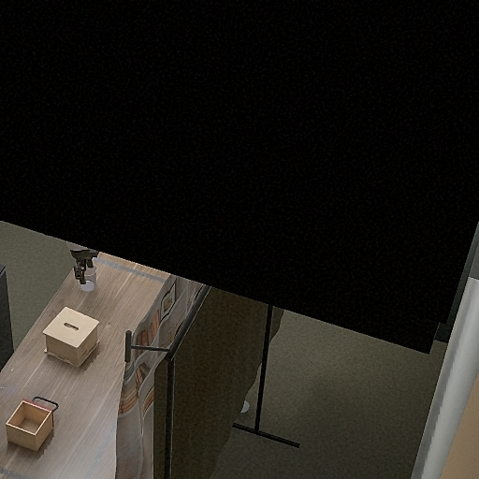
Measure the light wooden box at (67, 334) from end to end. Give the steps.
Actual size ~ 19.8 cm
Edge pixels: (47, 326), (95, 347)
Apparent size = sqrt((95 - 47)**2 + (347 - 326)**2) = 52 px
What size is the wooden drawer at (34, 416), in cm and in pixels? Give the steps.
Actual size ~ 18.9 cm
Edge pixels: (16, 444), (46, 399)
Apparent size = sqrt((46 - 16)**2 + (444 - 399)**2) = 54 px
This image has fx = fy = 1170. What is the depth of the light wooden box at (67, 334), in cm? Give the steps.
Depth = focal length * actual size / apparent size = 1170 * 19.8 / 52 = 445.5 cm
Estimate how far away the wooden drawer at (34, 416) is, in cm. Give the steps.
Depth = focal length * actual size / apparent size = 1170 * 18.9 / 54 = 409.5 cm
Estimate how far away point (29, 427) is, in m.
4.00
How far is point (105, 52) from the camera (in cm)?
287.7
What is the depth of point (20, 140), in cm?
260.2
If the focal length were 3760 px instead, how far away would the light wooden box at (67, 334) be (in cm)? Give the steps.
Depth = focal length * actual size / apparent size = 3760 * 19.8 / 52 = 1431.7 cm
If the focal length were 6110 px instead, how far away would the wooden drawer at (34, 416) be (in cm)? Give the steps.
Depth = focal length * actual size / apparent size = 6110 * 18.9 / 54 = 2138.5 cm
